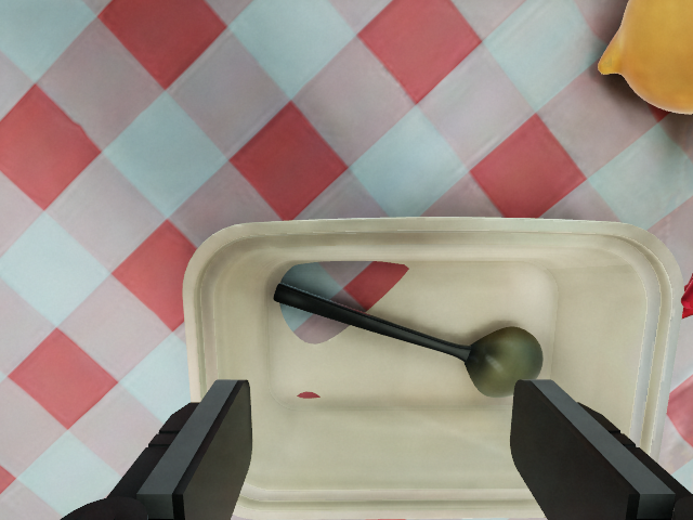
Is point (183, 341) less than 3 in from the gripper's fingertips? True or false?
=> False.
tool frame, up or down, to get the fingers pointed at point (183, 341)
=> Down.
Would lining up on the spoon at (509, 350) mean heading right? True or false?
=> True.
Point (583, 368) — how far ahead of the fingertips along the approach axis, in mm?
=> 82 mm.
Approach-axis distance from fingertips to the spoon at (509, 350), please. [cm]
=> 8.8 cm.
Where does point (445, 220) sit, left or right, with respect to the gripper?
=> Right.
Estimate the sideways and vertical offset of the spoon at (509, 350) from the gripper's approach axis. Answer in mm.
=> 67 mm to the right and 21 mm down.
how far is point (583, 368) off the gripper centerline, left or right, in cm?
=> 9.8 cm to the right.
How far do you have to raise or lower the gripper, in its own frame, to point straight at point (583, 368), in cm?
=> 2.7 cm down.
